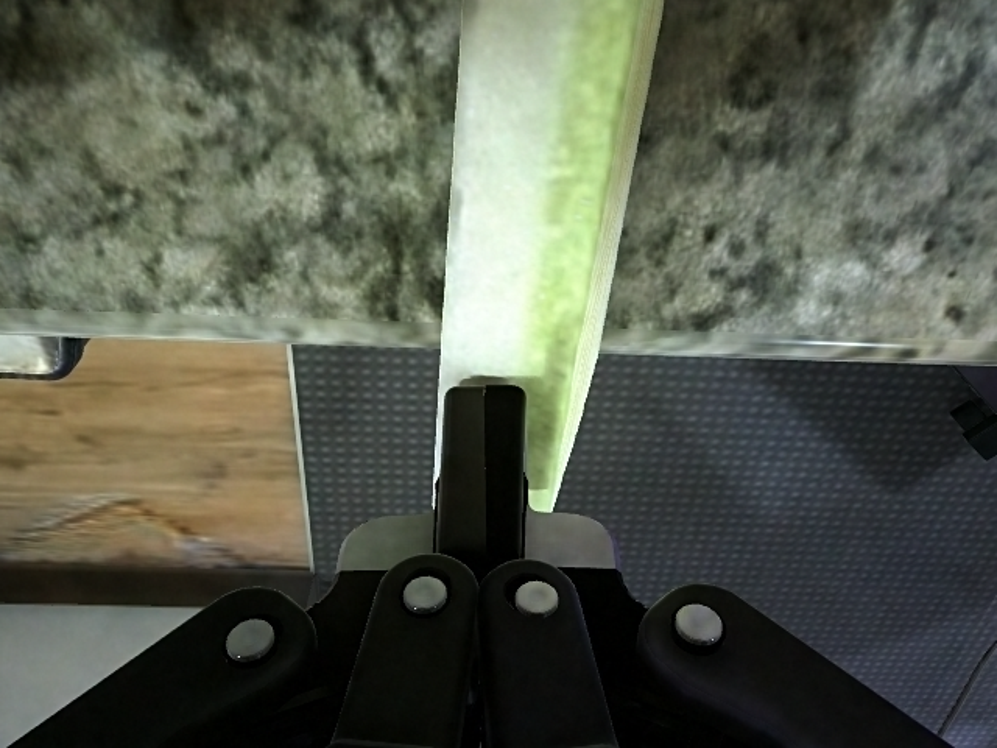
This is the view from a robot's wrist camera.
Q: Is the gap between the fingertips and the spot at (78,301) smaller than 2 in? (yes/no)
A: No
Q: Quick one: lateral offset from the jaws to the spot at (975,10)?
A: Right: 3.9 in
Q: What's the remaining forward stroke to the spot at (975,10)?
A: Around 2.6 in
